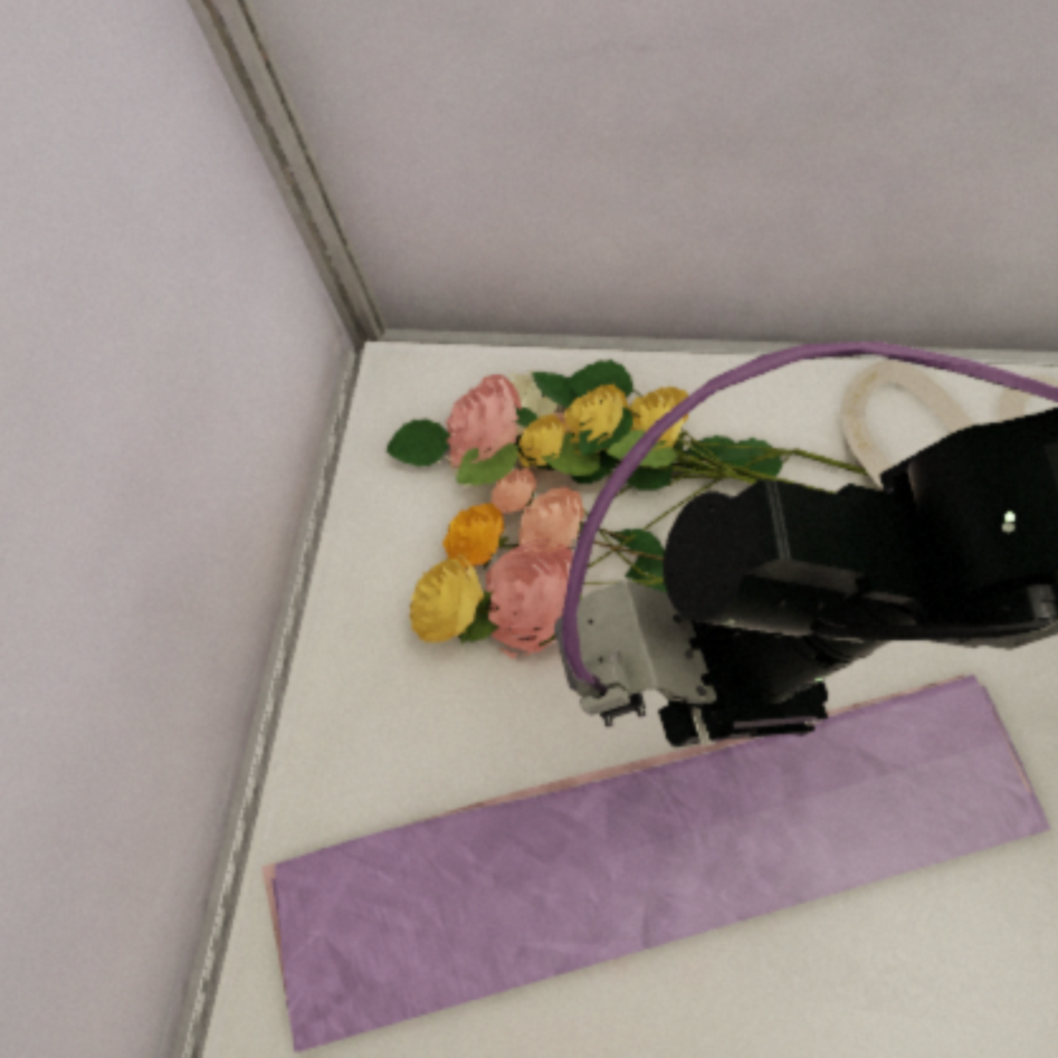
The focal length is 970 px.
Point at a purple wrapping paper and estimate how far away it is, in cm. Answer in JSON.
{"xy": [613, 884], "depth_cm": 69.2}
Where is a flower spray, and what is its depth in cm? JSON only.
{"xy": [553, 396], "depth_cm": 83.8}
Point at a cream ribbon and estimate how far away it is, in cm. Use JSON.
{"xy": [859, 423], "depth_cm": 82.5}
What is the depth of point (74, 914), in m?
0.583
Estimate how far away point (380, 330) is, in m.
0.992
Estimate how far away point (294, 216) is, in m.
0.814
